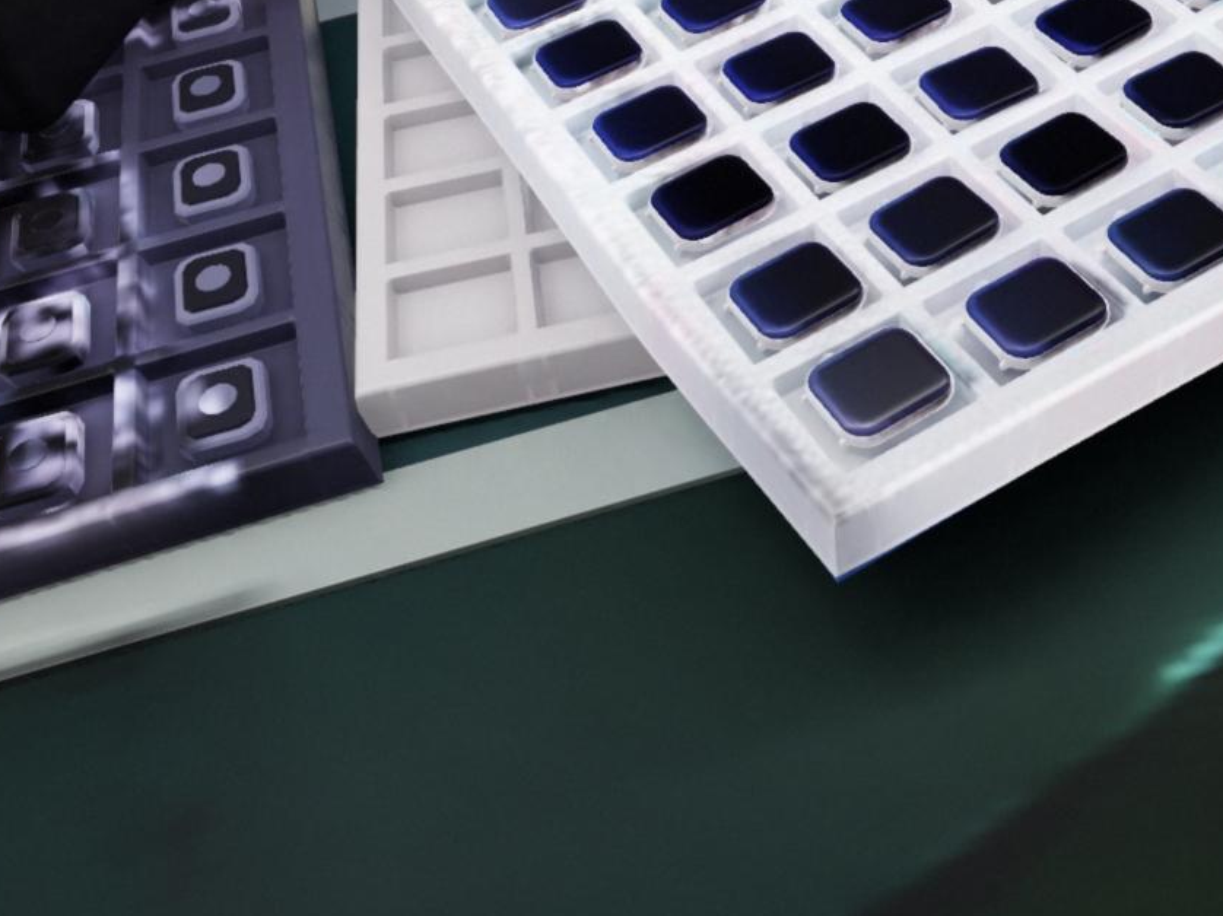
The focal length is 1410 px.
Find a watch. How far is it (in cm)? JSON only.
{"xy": [745, 194], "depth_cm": 54.5}
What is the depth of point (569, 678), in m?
0.502
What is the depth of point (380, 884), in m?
0.461
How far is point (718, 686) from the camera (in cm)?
49.4
